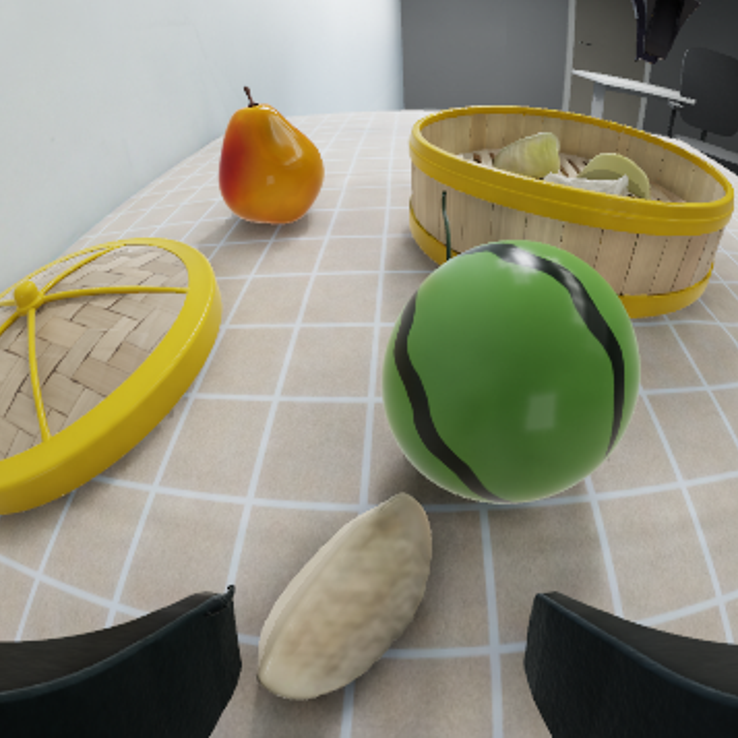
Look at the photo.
**For the fingers to point straight at the yellow rimmed bamboo steamer lid, how much horizontal and vertical travel is needed?**
Needs 14.7 cm to the left and 4.8 cm up to point at the yellow rimmed bamboo steamer lid.

**How far are you from the beige dumpling at (319, 612)? Measure from the fingertips.**
Estimated at 1.8 cm.

**In the wrist-mounted camera's picture, how far above or below the tool's aim does the green striped watermelon appear?**
Roughly 4.6 cm up.

**How much more forward travel do the fingers need to be level with the yellow rimmed bamboo steamer lid?**
5.8 cm ahead.

**What two moves in the plane normal to the approach direction would put the TCP in line with the orange red pear at (259, 137)?**
I'd say 8.2 cm to the left and 21.6 cm up.

